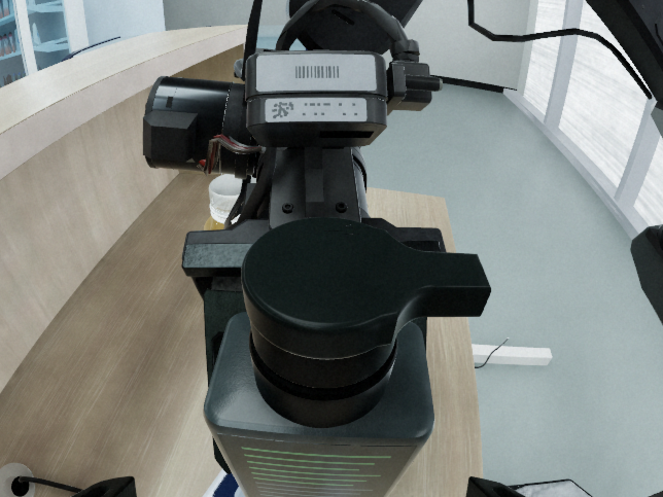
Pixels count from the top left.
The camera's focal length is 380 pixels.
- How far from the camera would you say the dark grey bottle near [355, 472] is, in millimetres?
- 98 mm
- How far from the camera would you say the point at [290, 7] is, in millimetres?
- 152 mm
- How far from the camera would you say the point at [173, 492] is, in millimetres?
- 248 mm
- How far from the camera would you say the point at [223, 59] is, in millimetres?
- 532 mm
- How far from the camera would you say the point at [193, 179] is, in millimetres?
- 656 mm
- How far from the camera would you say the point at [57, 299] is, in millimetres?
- 381 mm
